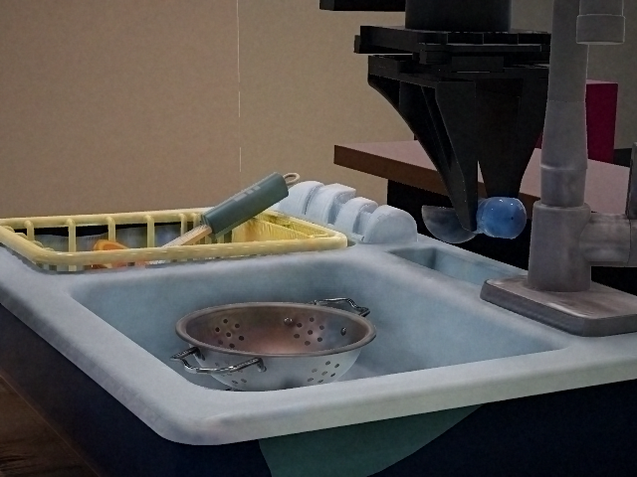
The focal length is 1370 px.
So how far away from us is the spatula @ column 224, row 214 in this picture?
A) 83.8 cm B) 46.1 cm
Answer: A)
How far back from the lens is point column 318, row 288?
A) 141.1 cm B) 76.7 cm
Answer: B)
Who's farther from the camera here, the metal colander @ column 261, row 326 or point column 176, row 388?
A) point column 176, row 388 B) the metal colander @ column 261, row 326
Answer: B)
